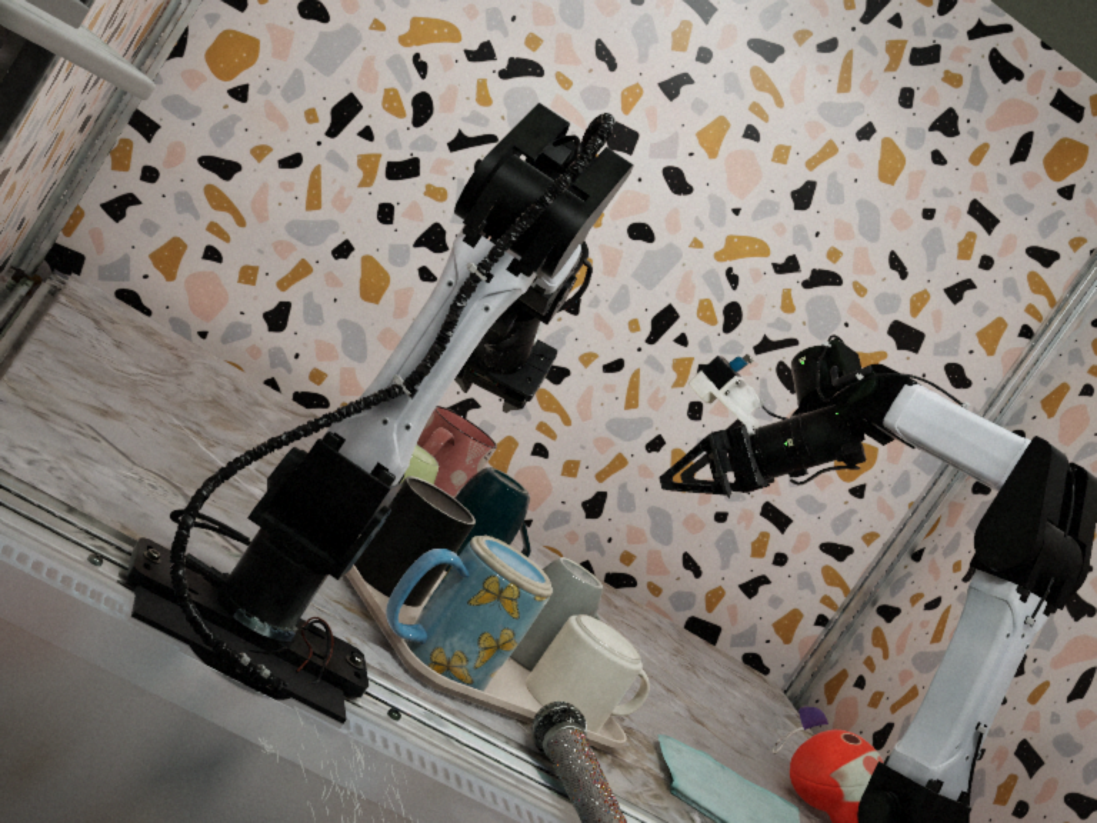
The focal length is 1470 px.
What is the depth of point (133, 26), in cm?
156.2
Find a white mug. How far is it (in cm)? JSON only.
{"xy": [593, 656], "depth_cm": 135.2}
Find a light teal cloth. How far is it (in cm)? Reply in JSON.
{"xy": [707, 797], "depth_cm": 139.7}
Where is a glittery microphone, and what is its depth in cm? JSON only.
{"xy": [594, 797], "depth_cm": 116.0}
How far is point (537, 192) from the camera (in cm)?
109.5
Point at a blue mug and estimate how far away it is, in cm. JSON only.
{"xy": [507, 589], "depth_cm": 124.7}
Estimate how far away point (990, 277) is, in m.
2.04
